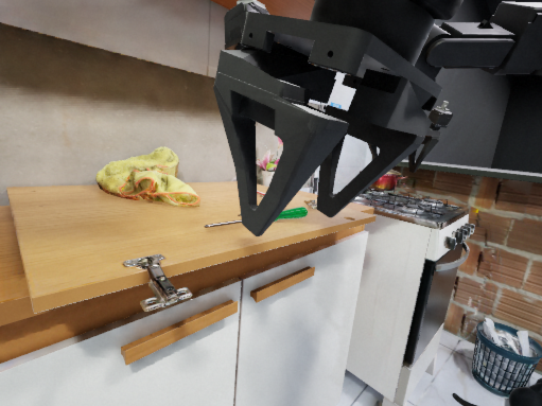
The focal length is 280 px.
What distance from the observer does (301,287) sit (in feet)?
2.171

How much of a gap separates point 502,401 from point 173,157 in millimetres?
1789

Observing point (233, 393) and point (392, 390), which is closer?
point (233, 393)

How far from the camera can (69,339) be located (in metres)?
0.335

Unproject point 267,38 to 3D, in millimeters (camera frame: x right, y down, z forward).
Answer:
(-1, -70, 118)

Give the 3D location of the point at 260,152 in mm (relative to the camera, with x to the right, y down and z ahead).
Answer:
(-41, -198, 1077)

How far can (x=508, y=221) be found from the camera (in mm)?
1498

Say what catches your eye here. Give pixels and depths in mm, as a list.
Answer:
- counter door [296,354]: 712 mm
- metal hinge hardware [161,302]: 276 mm
- waste basket [499,357]: 1287 mm
- yellow cloth [133,172]: 695 mm
- oven door [444,278]: 1135 mm
- green screwdriver [294,213]: 560 mm

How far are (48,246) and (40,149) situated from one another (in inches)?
15.99

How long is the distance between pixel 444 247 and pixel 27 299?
3.725 ft

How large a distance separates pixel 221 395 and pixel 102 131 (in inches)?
25.86

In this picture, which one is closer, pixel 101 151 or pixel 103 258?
pixel 103 258

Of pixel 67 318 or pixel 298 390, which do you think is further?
pixel 298 390

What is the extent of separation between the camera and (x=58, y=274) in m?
0.277

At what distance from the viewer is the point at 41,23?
566mm

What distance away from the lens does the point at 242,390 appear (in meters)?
0.582

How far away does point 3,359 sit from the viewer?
0.297m

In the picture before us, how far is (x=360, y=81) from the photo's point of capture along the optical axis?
188 mm
